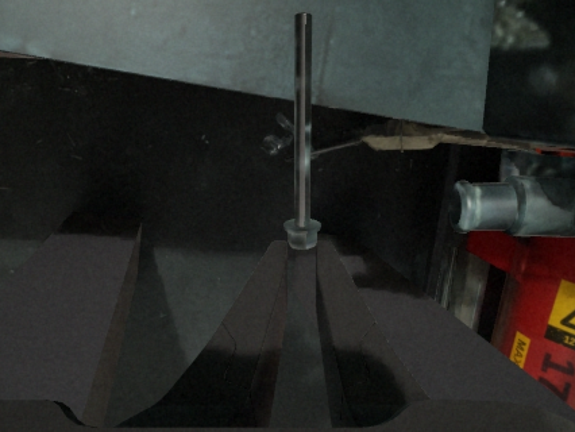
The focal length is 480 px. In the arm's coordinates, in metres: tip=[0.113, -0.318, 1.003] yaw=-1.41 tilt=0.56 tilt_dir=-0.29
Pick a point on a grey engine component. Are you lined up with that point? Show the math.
Grey engine component: at (564, 201)
Where the gripper would land: (194, 120)
Gap right in the picture ≈ 0.136 m
Gap up in the picture ≈ -0.002 m
Picture right, in the arm's axes = (cos(yaw), sin(yaw)) = (cos(-1.41), sin(-1.41)) = (0.160, -0.987)
Picture up, in the arm's axes = (-sin(yaw), cos(yaw)) = (0.987, 0.160)
Move = gap right × picture right + gap up × picture up = 0.136 × (0.160, -0.987) + (-0.002) × (0.987, 0.160) = (0.020, -0.135) m
Goal = tip + move = (0.113, -0.318) + (0.020, -0.135) = (0.133, -0.453) m
Distance to move = √(0.020² + (-0.135)²) = 0.136 m
Lined up (within 0.02 m)? 0.136 ≥ 0.02, so no
